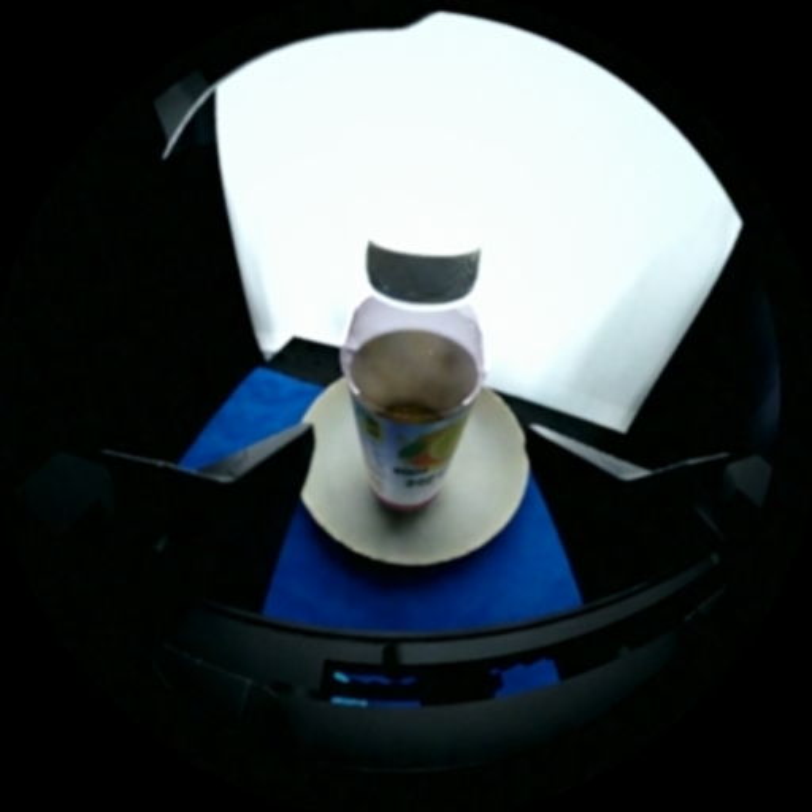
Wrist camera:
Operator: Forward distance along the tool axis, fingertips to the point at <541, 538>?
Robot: 5 centimeters in the pointing direction.
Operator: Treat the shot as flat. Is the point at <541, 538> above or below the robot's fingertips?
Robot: In the shot, the point at <541, 538> is below the robot's fingertips.
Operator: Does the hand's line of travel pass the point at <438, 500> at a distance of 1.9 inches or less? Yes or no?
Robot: no
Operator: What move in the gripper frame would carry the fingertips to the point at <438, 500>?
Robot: Move 2 centimeters right, 11 centimeters down and 8 centimeters forward.
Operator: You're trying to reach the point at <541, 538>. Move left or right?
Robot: From what I can see, right.
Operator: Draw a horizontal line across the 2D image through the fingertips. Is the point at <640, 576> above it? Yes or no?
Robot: No.
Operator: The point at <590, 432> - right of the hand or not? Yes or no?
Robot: yes
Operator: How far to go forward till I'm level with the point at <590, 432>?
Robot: 15 centimeters along the approach axis.
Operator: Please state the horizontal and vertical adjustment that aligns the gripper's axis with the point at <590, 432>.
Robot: To center the point at <590, 432> on the tool axis, the gripper moves 21 centimeters right and 8 centimeters down.
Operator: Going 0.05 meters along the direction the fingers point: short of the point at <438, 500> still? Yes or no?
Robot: yes
